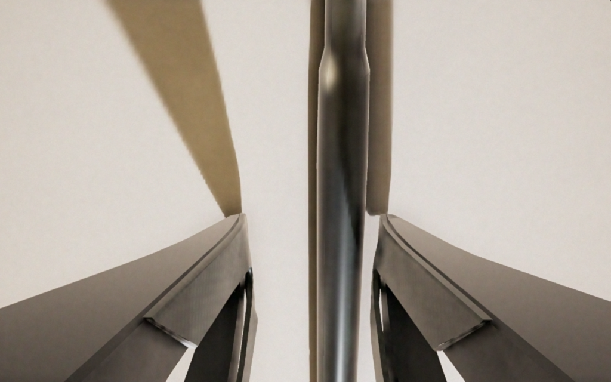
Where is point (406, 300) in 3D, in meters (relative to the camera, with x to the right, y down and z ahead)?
(0.014, 0.016, 0.074)

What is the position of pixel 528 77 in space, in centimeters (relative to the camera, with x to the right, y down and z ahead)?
(4.2, -2.1, 9.9)

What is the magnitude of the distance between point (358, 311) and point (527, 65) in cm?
6.1

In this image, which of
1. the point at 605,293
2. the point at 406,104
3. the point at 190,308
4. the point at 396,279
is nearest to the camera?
the point at 190,308

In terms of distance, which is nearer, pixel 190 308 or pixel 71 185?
pixel 190 308

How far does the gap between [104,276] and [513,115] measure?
0.081 metres

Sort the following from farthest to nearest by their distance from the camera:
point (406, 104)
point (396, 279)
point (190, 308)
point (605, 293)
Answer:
point (605, 293) → point (406, 104) → point (396, 279) → point (190, 308)

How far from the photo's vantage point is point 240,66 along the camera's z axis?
3.86 inches

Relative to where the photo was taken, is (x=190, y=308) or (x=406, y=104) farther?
(x=406, y=104)

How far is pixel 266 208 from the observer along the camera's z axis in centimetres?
11.3

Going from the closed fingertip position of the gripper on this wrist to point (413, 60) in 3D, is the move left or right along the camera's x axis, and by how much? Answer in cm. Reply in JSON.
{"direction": "right", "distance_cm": 1.9}

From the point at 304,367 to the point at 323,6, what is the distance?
0.090 meters

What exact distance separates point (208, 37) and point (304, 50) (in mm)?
18

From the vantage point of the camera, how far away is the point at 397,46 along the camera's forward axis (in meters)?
0.096

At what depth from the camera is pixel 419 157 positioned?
107mm

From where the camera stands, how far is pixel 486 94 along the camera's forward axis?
100 millimetres

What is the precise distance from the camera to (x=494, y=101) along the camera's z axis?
0.331 feet

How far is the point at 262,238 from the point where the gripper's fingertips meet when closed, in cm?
1.4

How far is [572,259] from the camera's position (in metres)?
0.118

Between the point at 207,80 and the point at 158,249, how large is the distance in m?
0.042

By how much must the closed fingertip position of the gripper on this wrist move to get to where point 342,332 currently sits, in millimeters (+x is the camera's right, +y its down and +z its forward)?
(7, 20, 7)

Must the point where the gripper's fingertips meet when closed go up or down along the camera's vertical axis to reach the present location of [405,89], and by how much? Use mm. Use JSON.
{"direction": "up", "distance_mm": 30}

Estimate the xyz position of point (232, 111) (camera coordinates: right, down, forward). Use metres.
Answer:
(-0.014, -0.016, 0.102)

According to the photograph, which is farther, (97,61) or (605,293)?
(605,293)

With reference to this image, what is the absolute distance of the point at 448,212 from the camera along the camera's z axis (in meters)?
0.113

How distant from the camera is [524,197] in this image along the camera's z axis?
0.363 ft

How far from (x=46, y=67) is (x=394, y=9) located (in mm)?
66
